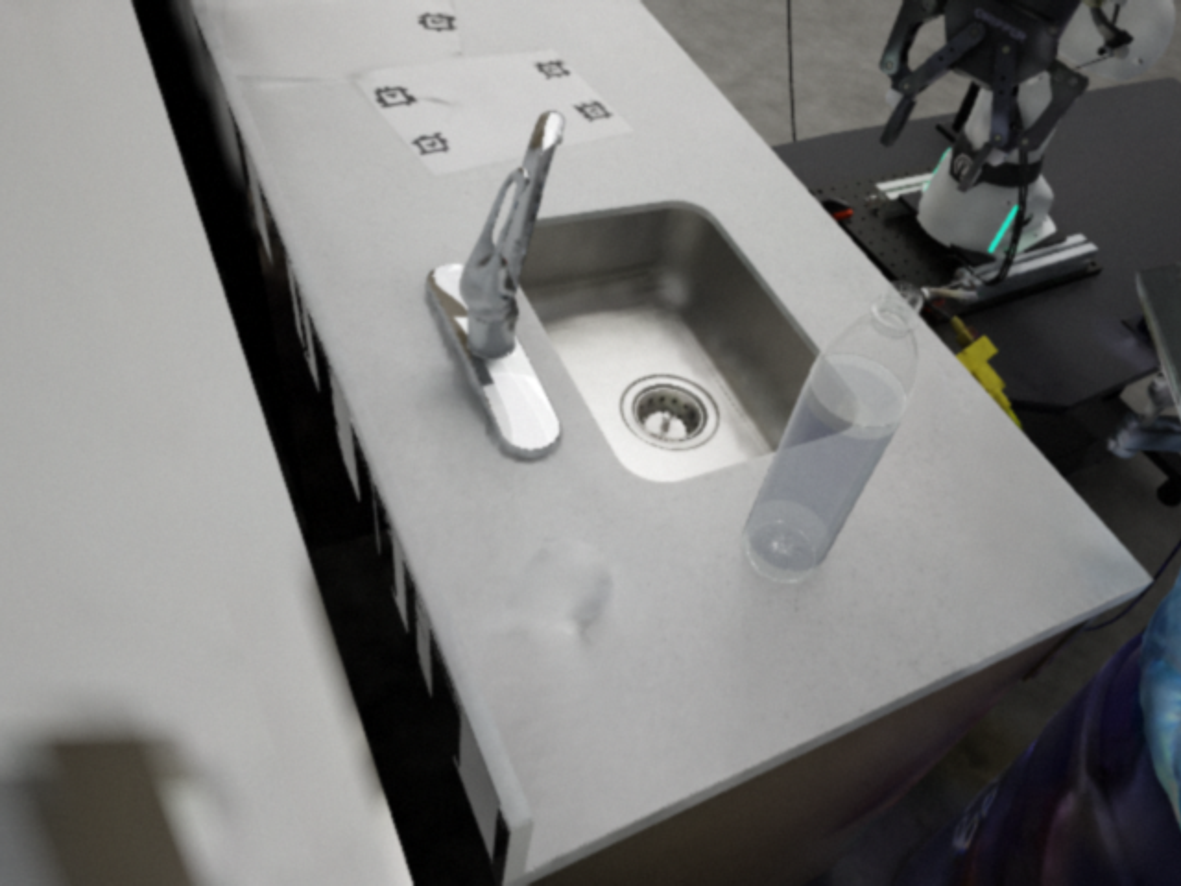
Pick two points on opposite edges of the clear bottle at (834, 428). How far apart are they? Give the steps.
Real size ≈ 7.1 cm
Edge pixels: (793, 408), (883, 453)
Size in the image = √((883 - 793)² + (453 - 408)²) = 101 px
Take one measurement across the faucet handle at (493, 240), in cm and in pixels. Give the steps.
Real size ≈ 11.0 cm
Edge pixels: (487, 322), (497, 193)
Size in the image = √((497 - 487)² + (322 - 193)²) = 129 px
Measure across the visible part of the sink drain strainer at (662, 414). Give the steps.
Real size ≈ 8.2 cm
Edge pixels: (634, 414), (703, 414)
Size in the image = 703 - 634 = 69 px
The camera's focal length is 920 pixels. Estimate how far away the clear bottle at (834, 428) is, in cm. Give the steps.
Distance from the camera = focal length · real size / size in the image = 920 · 7.1 / 101 = 64.7 cm
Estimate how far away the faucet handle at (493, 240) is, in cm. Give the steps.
Distance from the camera = focal length · real size / size in the image = 920 · 11.0 / 129 = 78.4 cm
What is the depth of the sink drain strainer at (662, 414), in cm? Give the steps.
Distance from the camera = focal length · real size / size in the image = 920 · 8.2 / 69 = 109.3 cm
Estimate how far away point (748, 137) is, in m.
1.225
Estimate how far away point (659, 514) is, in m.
0.792
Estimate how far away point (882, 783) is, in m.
1.073
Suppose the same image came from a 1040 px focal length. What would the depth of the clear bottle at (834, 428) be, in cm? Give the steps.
Distance from the camera = focal length · real size / size in the image = 1040 · 7.1 / 101 = 73.1 cm
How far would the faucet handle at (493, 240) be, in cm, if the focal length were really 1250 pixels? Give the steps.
Distance from the camera = focal length · real size / size in the image = 1250 · 11.0 / 129 = 106.6 cm
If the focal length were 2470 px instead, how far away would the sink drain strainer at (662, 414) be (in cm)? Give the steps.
Distance from the camera = focal length · real size / size in the image = 2470 · 8.2 / 69 = 293.5 cm
